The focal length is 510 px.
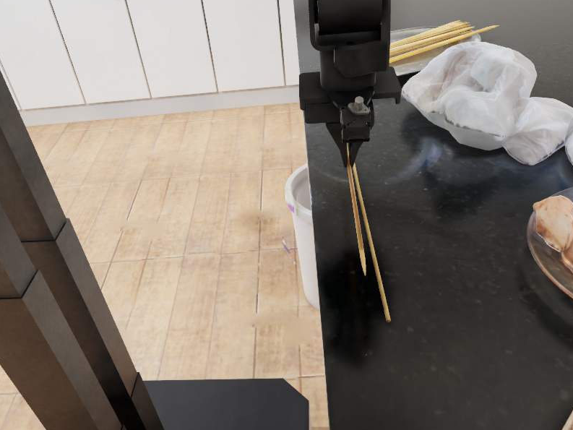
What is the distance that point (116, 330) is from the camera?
0.765m

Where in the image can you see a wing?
(550, 219)

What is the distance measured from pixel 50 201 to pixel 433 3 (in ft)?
3.449

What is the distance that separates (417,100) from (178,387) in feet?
2.834

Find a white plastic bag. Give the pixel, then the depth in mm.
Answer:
(468, 101), 640 mm

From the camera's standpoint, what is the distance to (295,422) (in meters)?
1.123

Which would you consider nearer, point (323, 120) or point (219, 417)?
point (323, 120)

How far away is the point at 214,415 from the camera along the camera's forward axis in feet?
3.780

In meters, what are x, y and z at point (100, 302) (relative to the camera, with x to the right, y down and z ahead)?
(-0.262, 0.124, 0.717)

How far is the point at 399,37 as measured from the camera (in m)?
1.069

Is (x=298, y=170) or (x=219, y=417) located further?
(x=298, y=170)

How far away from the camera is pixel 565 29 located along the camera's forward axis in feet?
3.492

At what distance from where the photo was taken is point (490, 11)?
1196 millimetres

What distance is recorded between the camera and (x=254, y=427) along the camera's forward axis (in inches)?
44.11

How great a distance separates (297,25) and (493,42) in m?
0.444

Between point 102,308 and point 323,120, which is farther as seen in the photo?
point 102,308

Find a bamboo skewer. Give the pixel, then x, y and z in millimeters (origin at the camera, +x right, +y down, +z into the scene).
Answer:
(356, 217), at (70, 3, 518)

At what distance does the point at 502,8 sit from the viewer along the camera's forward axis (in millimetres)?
1204

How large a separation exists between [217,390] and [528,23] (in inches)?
41.92

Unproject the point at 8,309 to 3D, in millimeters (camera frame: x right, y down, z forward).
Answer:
(-299, 102, 542)
